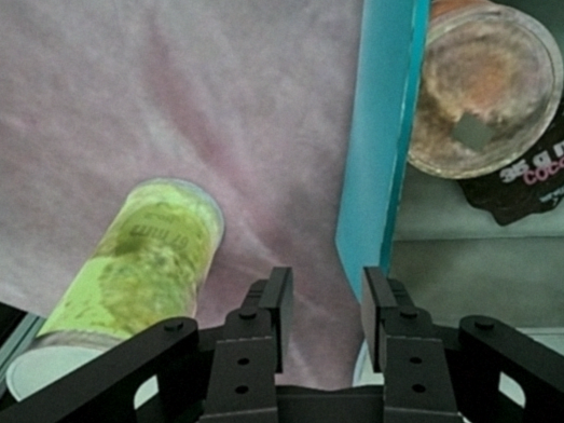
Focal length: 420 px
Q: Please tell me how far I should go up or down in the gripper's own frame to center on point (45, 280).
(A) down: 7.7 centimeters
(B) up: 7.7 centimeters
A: (A) down: 7.7 centimeters
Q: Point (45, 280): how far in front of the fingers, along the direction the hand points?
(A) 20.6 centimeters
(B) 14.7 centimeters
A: (A) 20.6 centimeters
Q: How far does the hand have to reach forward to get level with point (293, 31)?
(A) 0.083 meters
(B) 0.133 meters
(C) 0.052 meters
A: (B) 0.133 meters
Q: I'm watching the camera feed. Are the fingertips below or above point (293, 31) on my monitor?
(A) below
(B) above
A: (A) below
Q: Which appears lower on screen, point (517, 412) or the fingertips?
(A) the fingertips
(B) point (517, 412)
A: (B) point (517, 412)
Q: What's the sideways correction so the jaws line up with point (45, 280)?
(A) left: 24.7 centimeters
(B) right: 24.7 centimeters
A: (A) left: 24.7 centimeters
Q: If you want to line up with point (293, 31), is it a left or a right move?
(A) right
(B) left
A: (B) left
